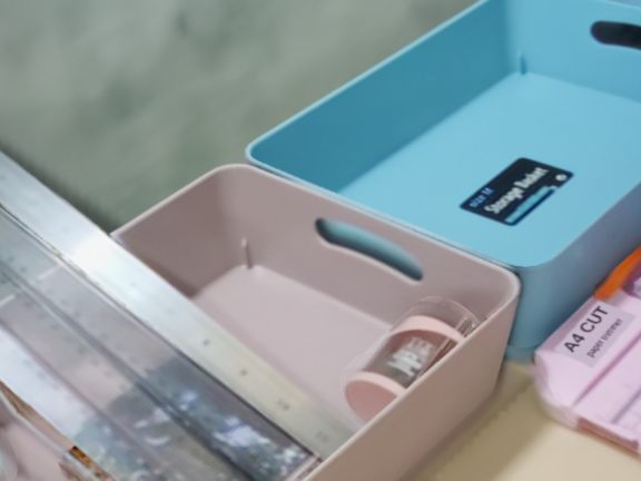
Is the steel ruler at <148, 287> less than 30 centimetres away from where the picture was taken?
No
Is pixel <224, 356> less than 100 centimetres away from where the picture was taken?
Yes
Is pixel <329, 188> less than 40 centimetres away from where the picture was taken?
No
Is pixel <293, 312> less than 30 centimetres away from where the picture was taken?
No
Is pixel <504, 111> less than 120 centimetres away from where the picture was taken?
Yes
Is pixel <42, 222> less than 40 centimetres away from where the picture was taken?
No
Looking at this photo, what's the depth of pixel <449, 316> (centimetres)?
64.5 centimetres
